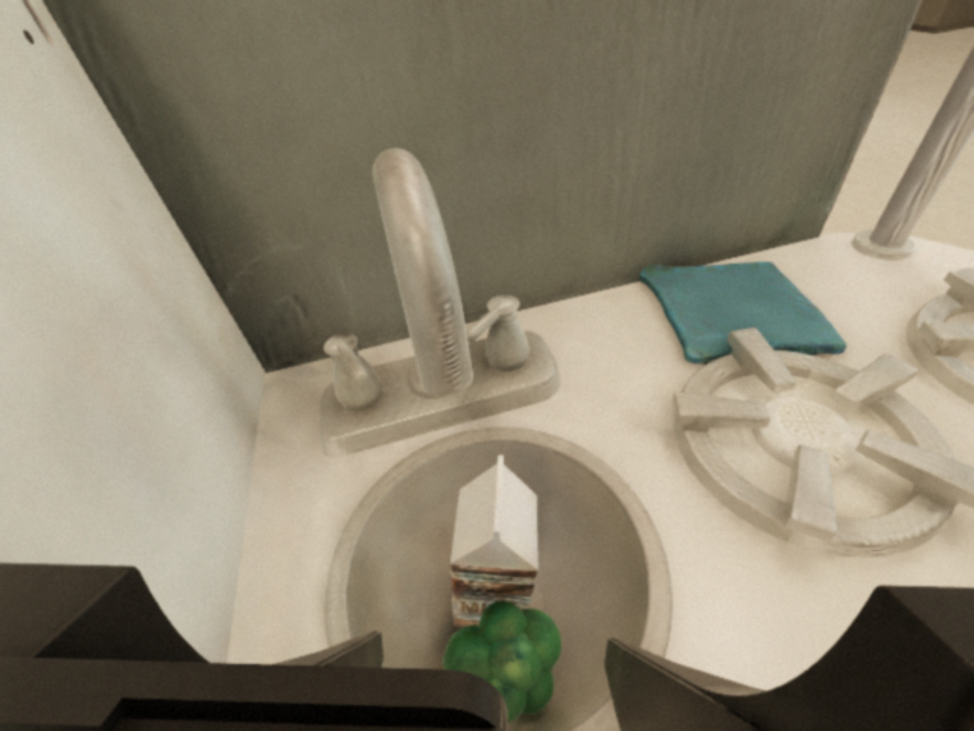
<question>quick check: the tap handle located at (x=352, y=367) left or right of the tool tip
Use a full sentence.</question>
<answer>In the photo, the tap handle located at (x=352, y=367) is found to the left of the gripper.</answer>
<question>What is the projected distance from the fingertips to the spot at (x=709, y=506) along the approach direction? Use a full sentence.</question>
<answer>In the gripper's forward direction, the gap from the tips to the spot at (x=709, y=506) measures 8.8 cm.</answer>
<question>Specify the displacement of the fingertips to the spout located at (x=442, y=300), resolved along the gripper's left-right, up-down and forward-back axes. Use a full sentence.</question>
<answer>The displacement from the fingertips to the spout located at (x=442, y=300) in the end-effector frame is 1.8 cm to the left, 10.1 cm up and 4.2 cm forward.</answer>
<question>How much should the hand move in the plane at right angles to the fingers to point right at the spot at (x=469, y=195)? Use a full sentence.</question>
<answer>Getting the TCP in line with the spot at (x=469, y=195) takes 1.8 cm to the left and 13.6 cm up.</answer>
<question>Is the spot at (x=709, y=506) within 4.7 cm of the gripper's line of approach? Yes or no?</question>
<answer>no</answer>
<question>What planar nudge makes the fingers point straight at the blue cloth located at (x=705, y=297)? Use a full sentence.</question>
<answer>For the TCP to aim directly at the blue cloth located at (x=705, y=297), the required in-plane correction is 15.4 cm to the right and 6.6 cm up.</answer>
<question>left/right + up/down from the gripper's centerline to the spot at (x=813, y=317)
Use a full sentence.</question>
<answer>To center the spot at (x=813, y=317) on the tool axis, the gripper moves 21.5 cm to the right and 5.9 cm up.</answer>
